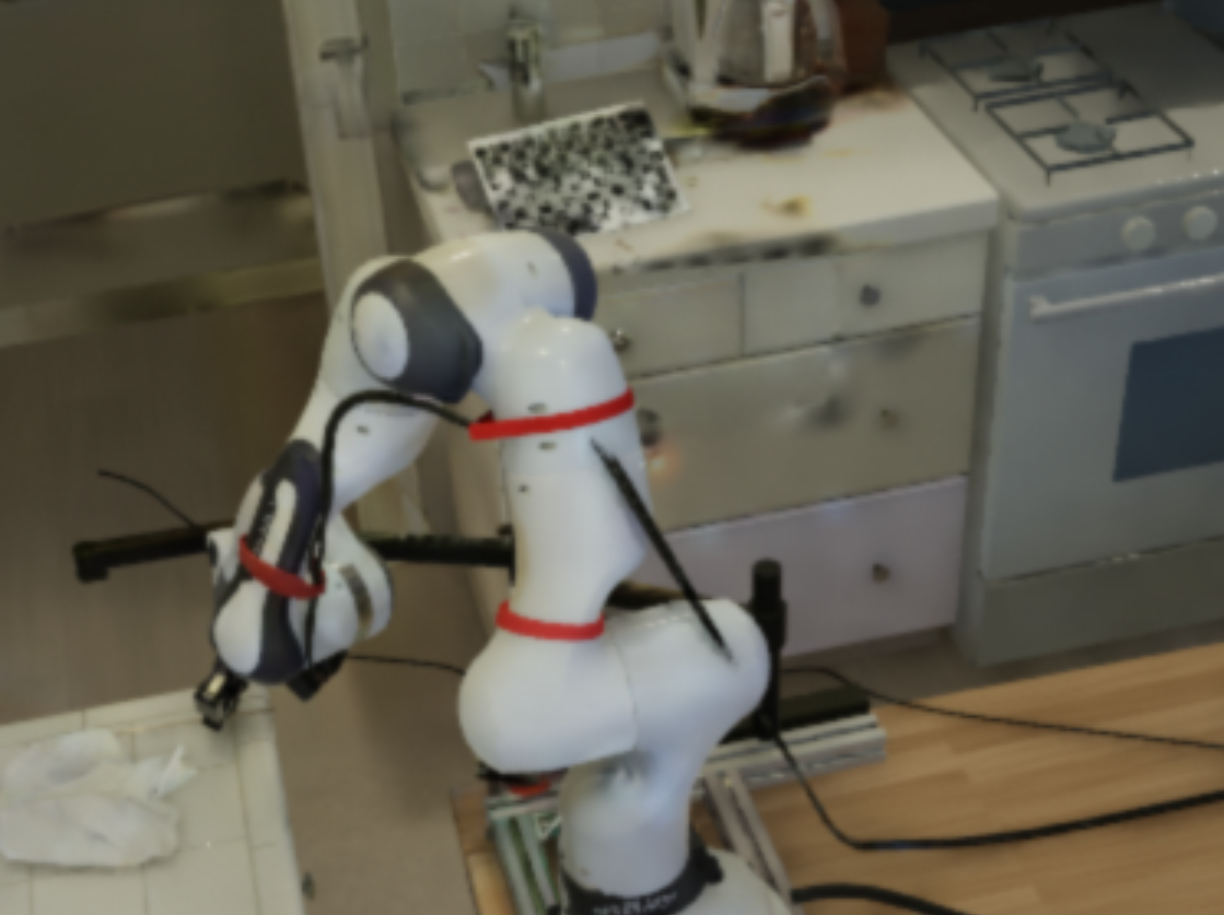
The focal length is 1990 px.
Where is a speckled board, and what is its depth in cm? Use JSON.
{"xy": [615, 175], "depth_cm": 295.3}
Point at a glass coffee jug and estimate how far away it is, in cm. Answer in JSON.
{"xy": [749, 40], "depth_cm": 309.9}
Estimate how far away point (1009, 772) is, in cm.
203.6
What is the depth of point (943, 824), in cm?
198.7
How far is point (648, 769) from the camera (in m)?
1.64
